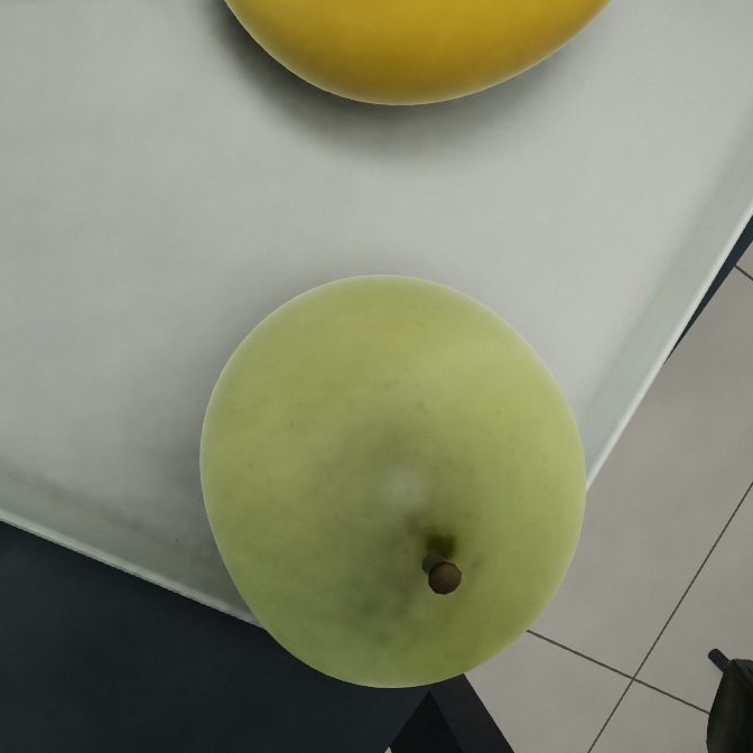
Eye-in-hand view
Input: Exercise: find the lateral displacement from the fingertips to the spot at 271,647. Answer in inches.
Output: left 1.0
Input: Which way to the spot at 67,489 from the tool tip, left or right?
Output: left
Input: Where does the pale green pear near 356,481 sit relative to the end effector, in its frame, along all three axes? Answer in inches.
Output: right 0.0, up 0.6 and forward 1.0
Input: If the gripper moves 7 inches in the direction it points, is it still short of the spot at 271,647, or not?
Output: No
Input: Forward distance along the gripper's axis, fingertips to the spot at 67,489? Answer in inches.
Output: 3.0
